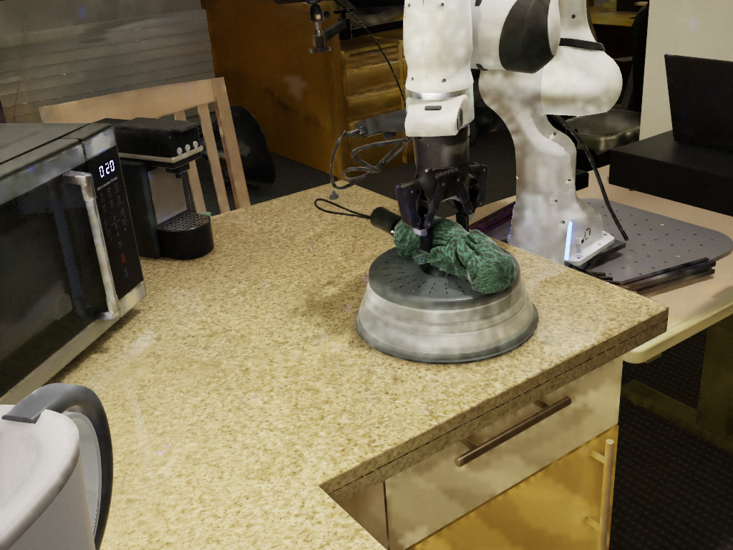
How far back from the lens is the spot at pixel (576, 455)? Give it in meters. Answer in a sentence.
Measured from the camera, the spot at pixel (576, 455) is 1.179 m away.
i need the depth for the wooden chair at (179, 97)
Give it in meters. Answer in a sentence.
Judging by eye, the wooden chair at (179, 97) is 1.985 m from the camera.
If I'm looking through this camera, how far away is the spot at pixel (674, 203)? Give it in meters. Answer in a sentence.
The spot at pixel (674, 203) has a depth from the camera of 1.897 m.
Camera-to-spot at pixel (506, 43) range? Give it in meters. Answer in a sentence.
Looking through the camera, the spot at pixel (506, 43) is about 1.006 m away.
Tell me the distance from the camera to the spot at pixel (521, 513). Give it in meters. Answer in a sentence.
The z-distance from the camera to the spot at pixel (521, 513) is 1.141 m.
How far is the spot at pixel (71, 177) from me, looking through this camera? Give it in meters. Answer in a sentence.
Looking through the camera, the spot at pixel (71, 177) is about 1.032 m away.
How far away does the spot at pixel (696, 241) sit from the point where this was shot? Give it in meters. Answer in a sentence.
The spot at pixel (696, 241) appears at a camera distance of 1.662 m.
